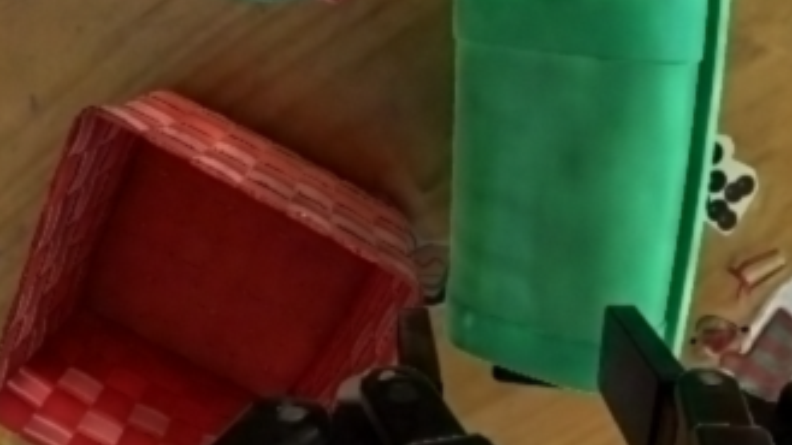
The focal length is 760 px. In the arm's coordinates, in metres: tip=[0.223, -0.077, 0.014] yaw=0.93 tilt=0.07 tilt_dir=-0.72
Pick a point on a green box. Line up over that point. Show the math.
Green box: pixel (629, 37)
Where the gripper would land: (492, 271)
Offset right in the image ≈ 0.028 m
Offset up in the image ≈ 0.068 m
Image right, in the arm's axes = (cos(yaw), sin(yaw)) = (cos(0.93), sin(0.93)) = (0.598, 0.802)
Image up, in the arm's axes = (-sin(yaw), cos(yaw)) = (-0.802, 0.598)
Move = offset right · image right + offset up · image up = 0.028 · (0.598, 0.802) + 0.068 · (-0.802, 0.598) = (-0.038, 0.063) m
Target = tip + move = (0.223, -0.077) + (-0.038, 0.063) = (0.185, -0.014) m
Distance to move = √((-0.038)² + 0.063²) = 0.074 m
Lined up already (within 0.02 m)? 0.074 ≥ 0.02, so no
